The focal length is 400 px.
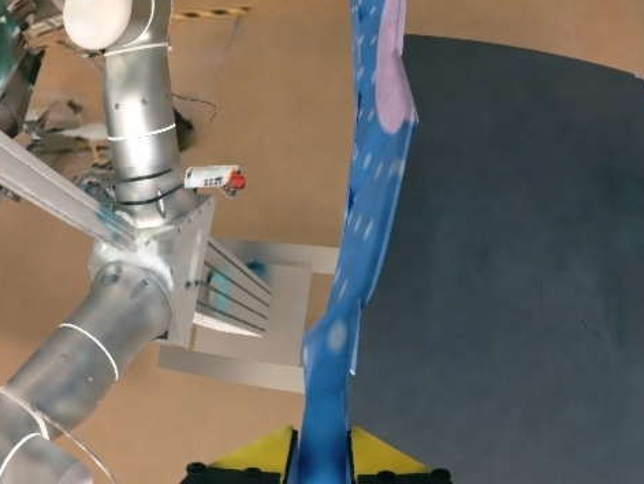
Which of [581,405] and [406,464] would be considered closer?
[406,464]

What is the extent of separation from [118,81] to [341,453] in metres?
0.646

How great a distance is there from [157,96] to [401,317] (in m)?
0.522

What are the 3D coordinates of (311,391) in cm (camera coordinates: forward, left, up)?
(10.5, 0.3, -4.1)

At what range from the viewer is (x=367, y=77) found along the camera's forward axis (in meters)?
0.256

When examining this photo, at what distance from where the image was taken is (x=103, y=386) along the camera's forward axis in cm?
48.5

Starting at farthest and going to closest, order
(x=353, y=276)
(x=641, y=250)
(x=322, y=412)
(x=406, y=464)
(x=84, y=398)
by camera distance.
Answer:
(x=641, y=250) > (x=84, y=398) > (x=353, y=276) > (x=322, y=412) > (x=406, y=464)

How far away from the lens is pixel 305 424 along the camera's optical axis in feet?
0.312

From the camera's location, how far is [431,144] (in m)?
0.687

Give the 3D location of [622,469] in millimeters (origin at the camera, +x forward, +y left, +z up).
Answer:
(464, -503, -374)

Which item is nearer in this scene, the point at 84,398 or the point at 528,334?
the point at 84,398

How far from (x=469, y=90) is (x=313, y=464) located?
0.776 meters

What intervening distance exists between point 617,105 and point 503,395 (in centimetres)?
65.8

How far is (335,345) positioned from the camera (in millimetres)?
114

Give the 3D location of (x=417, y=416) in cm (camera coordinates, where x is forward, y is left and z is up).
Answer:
(54.8, -14.2, -25.8)

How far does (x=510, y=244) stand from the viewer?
613mm

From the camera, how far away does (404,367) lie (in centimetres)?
57.5

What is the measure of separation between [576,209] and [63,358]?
839 millimetres

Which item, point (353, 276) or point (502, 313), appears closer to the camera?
point (353, 276)

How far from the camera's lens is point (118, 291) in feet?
1.892

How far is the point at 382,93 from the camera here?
0.217 meters

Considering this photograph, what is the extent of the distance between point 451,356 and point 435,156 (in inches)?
13.39

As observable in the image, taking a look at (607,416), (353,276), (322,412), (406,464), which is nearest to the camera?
(406,464)
